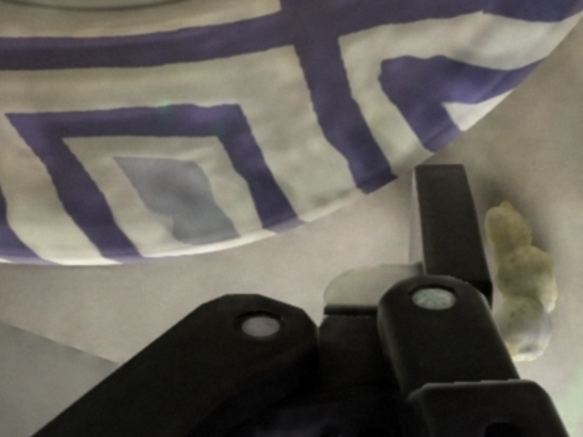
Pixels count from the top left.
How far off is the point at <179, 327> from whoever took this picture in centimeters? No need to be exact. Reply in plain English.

Approximately 12 cm.

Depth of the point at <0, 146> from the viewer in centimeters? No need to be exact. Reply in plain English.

Around 15 cm.

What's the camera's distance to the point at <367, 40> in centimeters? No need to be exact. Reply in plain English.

14 cm.

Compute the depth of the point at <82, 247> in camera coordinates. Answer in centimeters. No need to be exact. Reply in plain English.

Roughly 14 cm from the viewpoint.

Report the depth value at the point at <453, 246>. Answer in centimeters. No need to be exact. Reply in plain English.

Roughly 14 cm from the viewpoint.

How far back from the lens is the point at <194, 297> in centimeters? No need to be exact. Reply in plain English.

That's 19 cm.

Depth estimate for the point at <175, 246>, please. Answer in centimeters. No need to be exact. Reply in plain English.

About 14 cm.

